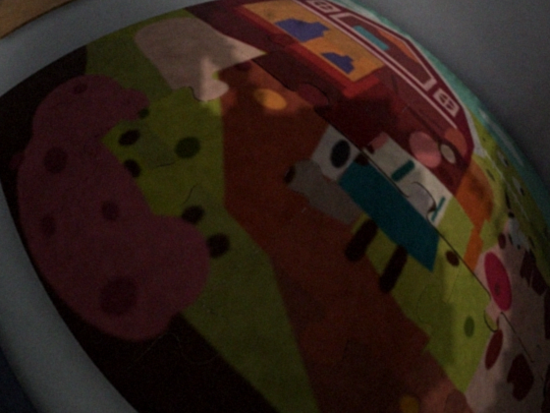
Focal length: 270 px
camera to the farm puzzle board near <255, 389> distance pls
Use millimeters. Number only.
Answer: 47
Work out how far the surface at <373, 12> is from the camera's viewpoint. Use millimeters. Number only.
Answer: 152
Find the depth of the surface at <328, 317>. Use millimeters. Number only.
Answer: 58
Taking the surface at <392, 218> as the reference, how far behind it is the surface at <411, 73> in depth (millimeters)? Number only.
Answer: 46
